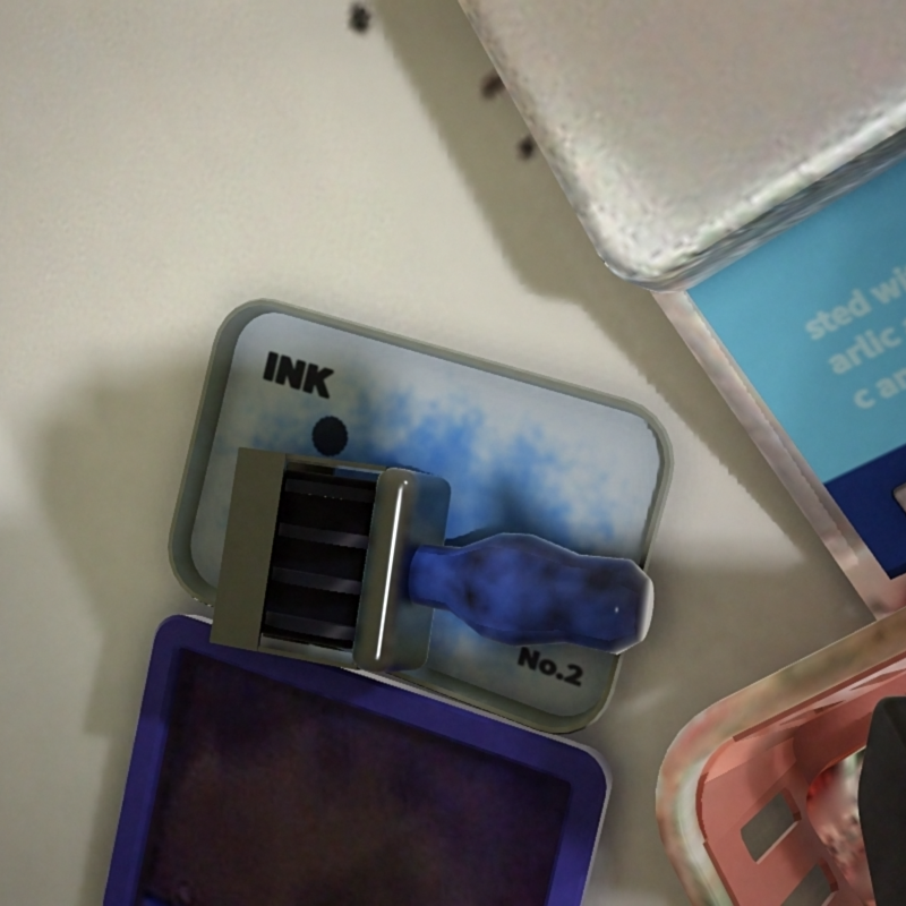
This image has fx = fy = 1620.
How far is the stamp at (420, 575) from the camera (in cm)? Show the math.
Actual size ~ 8.7 cm
Endpoints: (224, 546), (652, 610)
Size in the image = sqrt((652 - 224)**2 + (610 - 546)**2) = 433 px
Distance from the camera = focal length * actual size / size in the image = 1620 * 8.7 / 433 = 32.5 cm
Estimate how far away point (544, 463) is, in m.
0.328
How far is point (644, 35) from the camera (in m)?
0.232
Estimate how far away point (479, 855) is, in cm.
33.2
